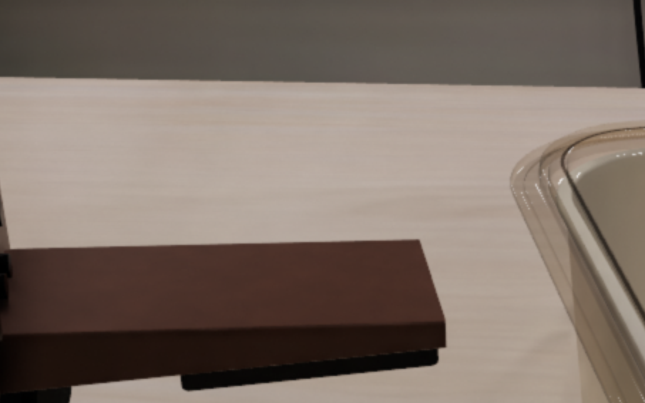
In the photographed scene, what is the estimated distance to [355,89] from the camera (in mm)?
661

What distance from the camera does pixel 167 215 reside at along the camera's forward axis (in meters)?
0.57

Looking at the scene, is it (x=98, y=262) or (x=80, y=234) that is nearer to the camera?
(x=98, y=262)

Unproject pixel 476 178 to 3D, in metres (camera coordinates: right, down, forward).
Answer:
(0.052, -0.008, 0.576)

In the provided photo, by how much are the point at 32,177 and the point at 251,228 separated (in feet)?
0.31

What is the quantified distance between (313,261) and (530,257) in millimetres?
279

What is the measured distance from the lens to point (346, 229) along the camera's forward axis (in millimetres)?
547

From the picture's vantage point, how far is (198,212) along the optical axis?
566mm

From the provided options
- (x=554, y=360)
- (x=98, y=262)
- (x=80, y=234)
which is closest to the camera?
(x=98, y=262)

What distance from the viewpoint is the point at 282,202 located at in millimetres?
569

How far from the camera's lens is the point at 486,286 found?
1.655 ft

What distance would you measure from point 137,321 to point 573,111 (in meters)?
0.41

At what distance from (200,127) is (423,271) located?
0.39 meters

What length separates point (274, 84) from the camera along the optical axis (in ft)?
2.20

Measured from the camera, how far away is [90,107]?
0.66 m

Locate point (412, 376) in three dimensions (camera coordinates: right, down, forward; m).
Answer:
(0.024, 0.047, 0.460)

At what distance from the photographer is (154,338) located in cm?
23.0

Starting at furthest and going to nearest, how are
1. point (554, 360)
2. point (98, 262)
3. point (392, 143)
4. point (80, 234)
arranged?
point (392, 143)
point (80, 234)
point (554, 360)
point (98, 262)

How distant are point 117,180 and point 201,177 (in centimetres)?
2.9

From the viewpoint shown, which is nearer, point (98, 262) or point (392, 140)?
point (98, 262)

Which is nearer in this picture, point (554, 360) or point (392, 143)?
point (554, 360)

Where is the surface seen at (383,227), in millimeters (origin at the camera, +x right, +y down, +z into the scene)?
(20, 8, 547)

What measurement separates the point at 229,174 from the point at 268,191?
2.1 centimetres
